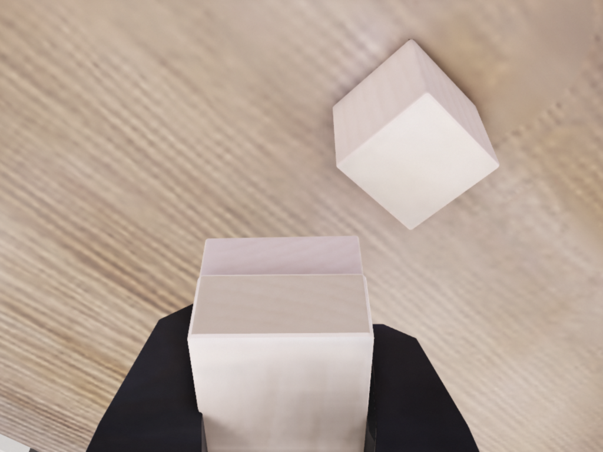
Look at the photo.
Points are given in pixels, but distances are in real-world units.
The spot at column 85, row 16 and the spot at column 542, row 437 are 240 mm apart.
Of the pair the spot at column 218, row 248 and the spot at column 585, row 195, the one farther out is the spot at column 585, row 195.
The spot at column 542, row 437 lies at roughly 283 mm from the camera.
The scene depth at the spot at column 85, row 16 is 172 mm.
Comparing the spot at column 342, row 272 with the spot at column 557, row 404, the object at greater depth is the spot at column 557, row 404.
